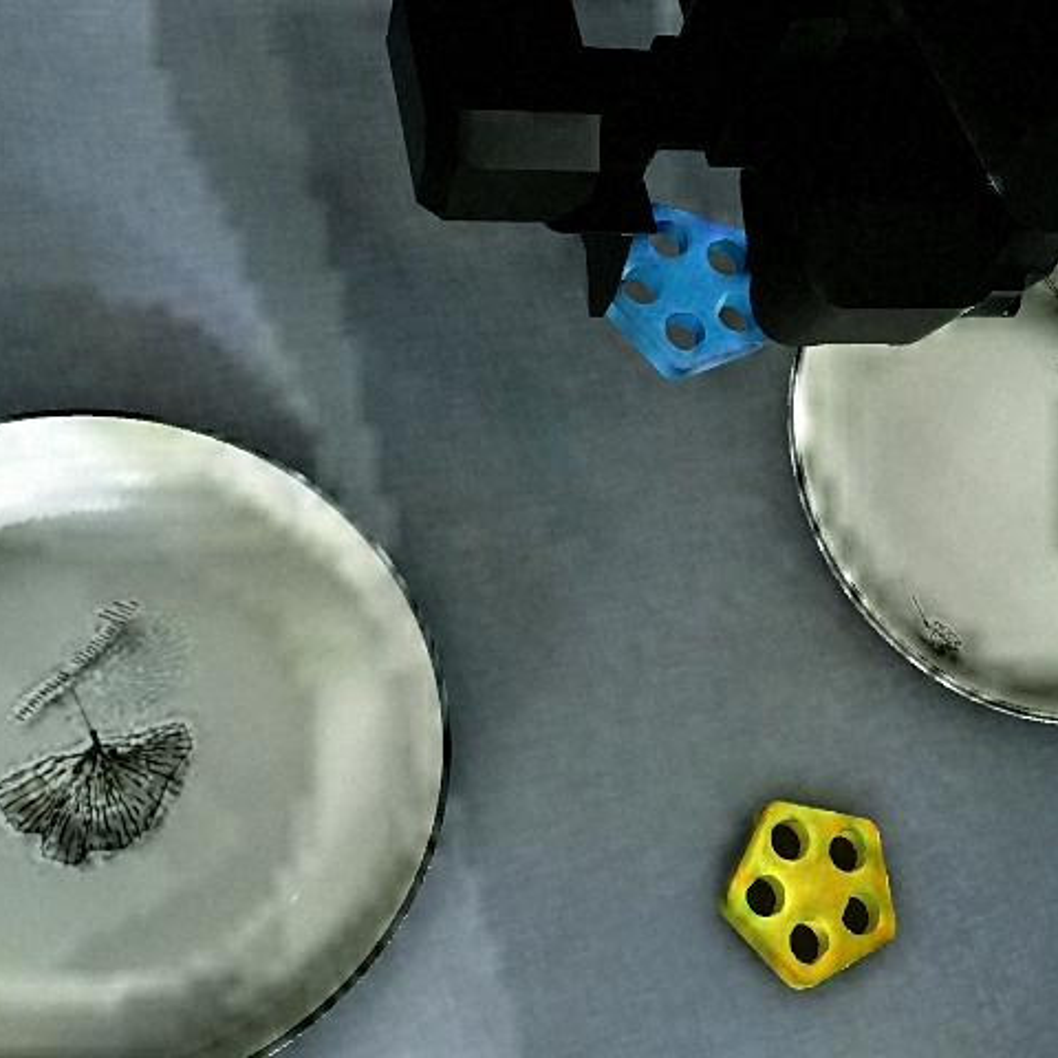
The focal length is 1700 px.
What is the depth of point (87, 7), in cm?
51.4
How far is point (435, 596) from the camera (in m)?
0.494
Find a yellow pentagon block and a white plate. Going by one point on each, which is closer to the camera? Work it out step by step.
Yellow pentagon block: pixel (803, 878), depth ≈ 49.7 cm
White plate: pixel (995, 461), depth ≈ 56.9 cm
Comparison: 49.7 < 56.9
Closer: yellow pentagon block
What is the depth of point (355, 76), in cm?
53.8
